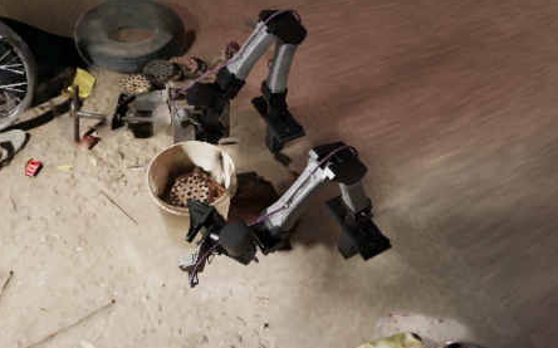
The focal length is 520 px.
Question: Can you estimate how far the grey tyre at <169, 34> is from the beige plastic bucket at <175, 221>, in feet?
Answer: 3.1

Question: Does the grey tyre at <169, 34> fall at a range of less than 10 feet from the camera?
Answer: Yes.

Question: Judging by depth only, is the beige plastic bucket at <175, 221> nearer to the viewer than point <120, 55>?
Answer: Yes.

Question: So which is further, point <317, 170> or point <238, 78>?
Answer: point <238, 78>

